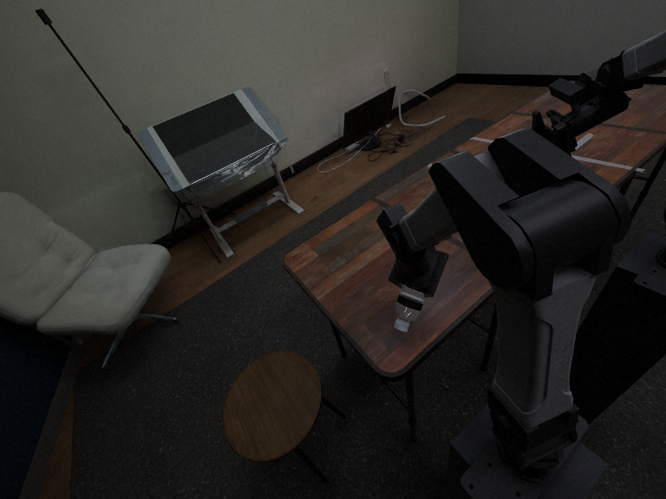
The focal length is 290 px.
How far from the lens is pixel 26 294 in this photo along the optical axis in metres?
1.499

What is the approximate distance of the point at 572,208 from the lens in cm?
20.4

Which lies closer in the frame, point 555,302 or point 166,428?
point 555,302

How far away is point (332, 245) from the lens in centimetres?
103.3

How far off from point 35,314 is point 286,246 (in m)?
1.447

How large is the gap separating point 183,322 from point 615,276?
2099 millimetres

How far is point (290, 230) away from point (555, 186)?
2.231 m

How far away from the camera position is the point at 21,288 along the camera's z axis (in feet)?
4.881

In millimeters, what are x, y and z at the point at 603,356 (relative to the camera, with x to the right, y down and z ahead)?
(686, 271, 730)

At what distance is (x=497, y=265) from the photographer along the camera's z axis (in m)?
0.226

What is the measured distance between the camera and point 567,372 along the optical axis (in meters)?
0.287

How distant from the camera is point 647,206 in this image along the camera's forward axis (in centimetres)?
168.8

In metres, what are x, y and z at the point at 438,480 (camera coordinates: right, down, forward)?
(0.380, 0.833, 1.039)

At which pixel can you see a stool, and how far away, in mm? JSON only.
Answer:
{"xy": [251, 423], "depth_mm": 907}

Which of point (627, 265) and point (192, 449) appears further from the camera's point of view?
point (192, 449)

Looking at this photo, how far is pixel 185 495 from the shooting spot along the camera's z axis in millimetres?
1196

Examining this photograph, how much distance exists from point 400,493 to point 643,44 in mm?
1387

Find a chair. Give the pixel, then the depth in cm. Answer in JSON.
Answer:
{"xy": [53, 291], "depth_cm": 160.7}

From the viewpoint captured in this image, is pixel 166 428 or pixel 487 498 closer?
pixel 487 498
